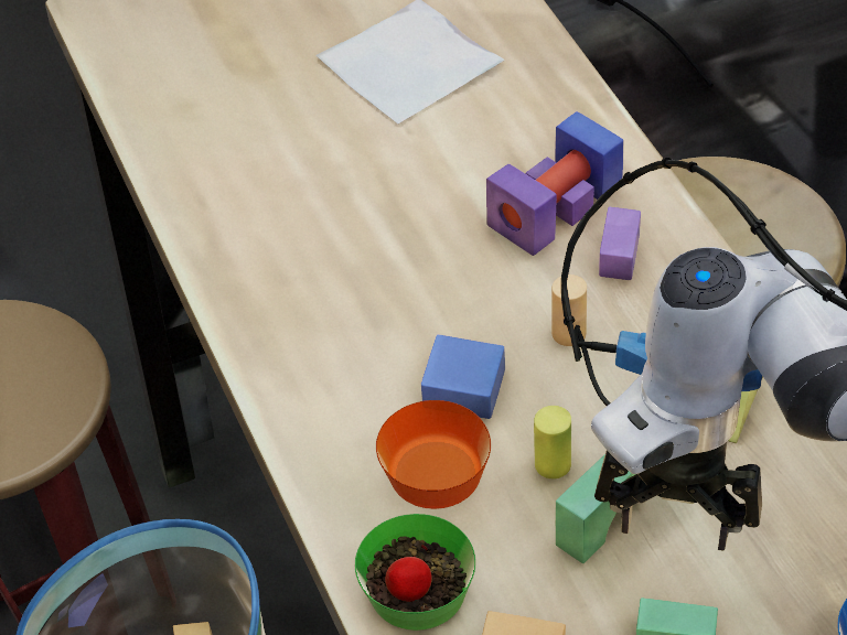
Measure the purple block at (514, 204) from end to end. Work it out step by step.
Actual size ~ 9.7 cm
Opposite edges: (486, 186), (555, 232)
Apparent size = sqrt((555 - 486)**2 + (232 - 186)**2) = 83 px
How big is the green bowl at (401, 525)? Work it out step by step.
Actual size ~ 12.0 cm
Opposite edges: (369, 599), (468, 538)
Apparent size = sqrt((468 - 369)**2 + (599 - 538)**2) = 116 px
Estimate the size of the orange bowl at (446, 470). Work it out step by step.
Actual size ~ 12.1 cm
Opposite edges: (388, 479), (485, 425)
Apparent size = sqrt((485 - 388)**2 + (479 - 425)**2) = 111 px
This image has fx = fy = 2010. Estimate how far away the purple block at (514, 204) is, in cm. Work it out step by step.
Depth = focal length * actual size / apparent size = 2010 * 9.7 / 83 = 234.9 cm
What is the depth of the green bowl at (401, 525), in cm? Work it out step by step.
Depth = focal length * actual size / apparent size = 2010 * 12.0 / 116 = 207.9 cm
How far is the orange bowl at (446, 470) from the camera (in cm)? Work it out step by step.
Depth = focal length * actual size / apparent size = 2010 * 12.1 / 111 = 219.1 cm
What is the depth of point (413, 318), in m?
2.26
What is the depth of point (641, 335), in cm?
186.1
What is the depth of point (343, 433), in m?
2.15
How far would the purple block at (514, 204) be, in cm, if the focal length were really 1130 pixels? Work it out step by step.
Depth = focal length * actual size / apparent size = 1130 * 9.7 / 83 = 132.1 cm
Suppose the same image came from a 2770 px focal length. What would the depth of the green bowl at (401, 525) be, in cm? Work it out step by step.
Depth = focal length * actual size / apparent size = 2770 * 12.0 / 116 = 286.6 cm
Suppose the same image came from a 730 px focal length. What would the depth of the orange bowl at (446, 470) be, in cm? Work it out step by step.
Depth = focal length * actual size / apparent size = 730 * 12.1 / 111 = 79.6 cm
